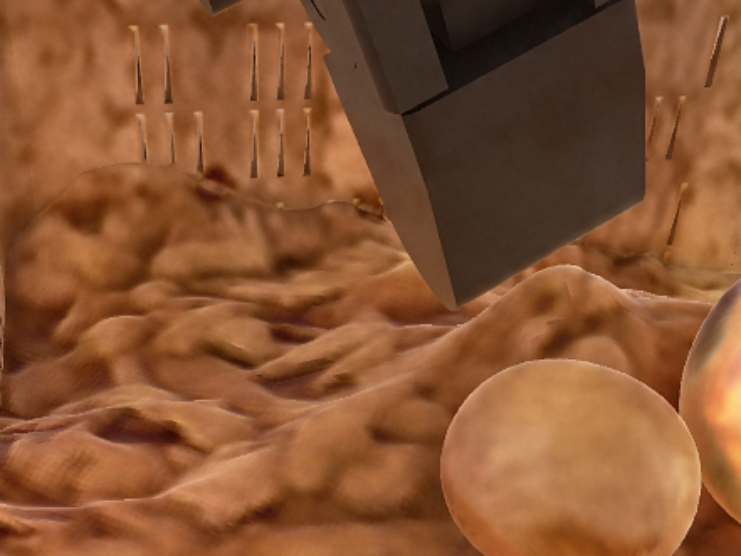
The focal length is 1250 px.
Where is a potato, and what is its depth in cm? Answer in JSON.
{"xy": [562, 503], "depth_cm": 26.5}
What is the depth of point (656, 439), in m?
0.273
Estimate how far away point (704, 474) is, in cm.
29.8
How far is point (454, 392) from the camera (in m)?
0.343
